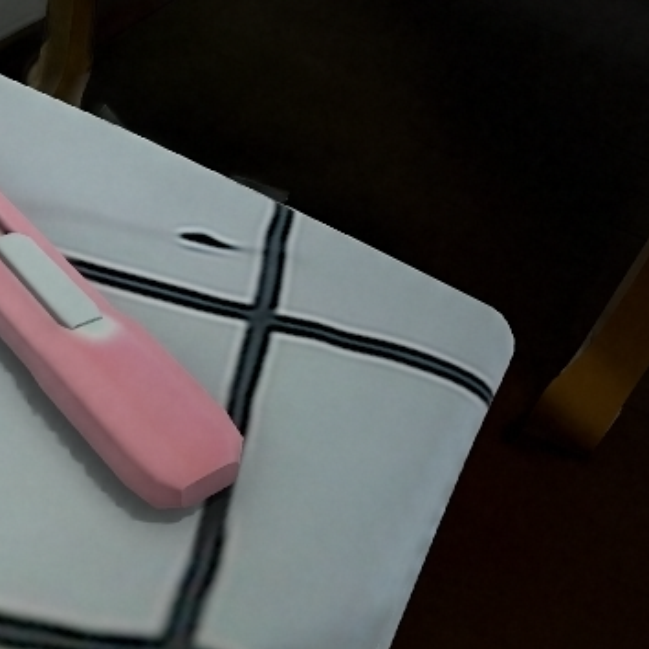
What distance is there between the pink utility knife at (94, 347) and pixel (626, 563)?
33.6 inches

Length of the straight line joining pixel (593, 307) and pixel (246, 558)?
44.4 inches

How far away from the viewer does pixel (593, 307) sit?
47.8 inches

Which lies at a shorter distance from the camera: pixel (275, 318) or the pink utility knife at (94, 347)?
the pink utility knife at (94, 347)

How far back from the lens is pixel (481, 501)?
36.1 inches

How much distance separates the camera from pixel (626, 563)?
35.9 inches

Which is closer to where the photo was taken from, pixel (246, 558) or pixel (72, 103)?
pixel (246, 558)

What's the distance from my viewpoint to pixel (4, 261)?
6.1 inches

